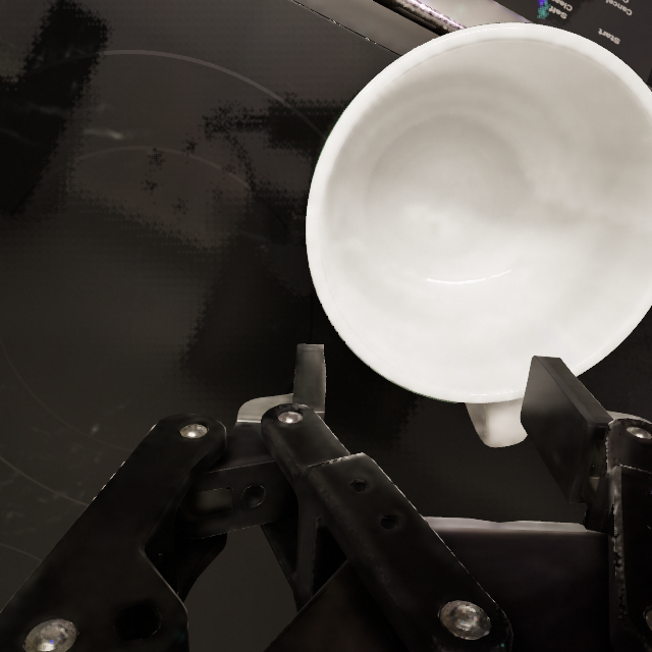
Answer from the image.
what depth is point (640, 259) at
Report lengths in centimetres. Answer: Seen from the camera, point (640, 259) lies at a depth of 20.8 centimetres.
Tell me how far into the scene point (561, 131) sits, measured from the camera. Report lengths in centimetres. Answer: From where the picture was taken, point (561, 131) is about 24.3 centimetres away.
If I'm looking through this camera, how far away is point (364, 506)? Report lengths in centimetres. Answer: The range from the camera to point (364, 506) is 9.1 centimetres.
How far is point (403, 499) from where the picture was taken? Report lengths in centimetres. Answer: Point (403, 499) lies at roughly 9.3 centimetres from the camera.
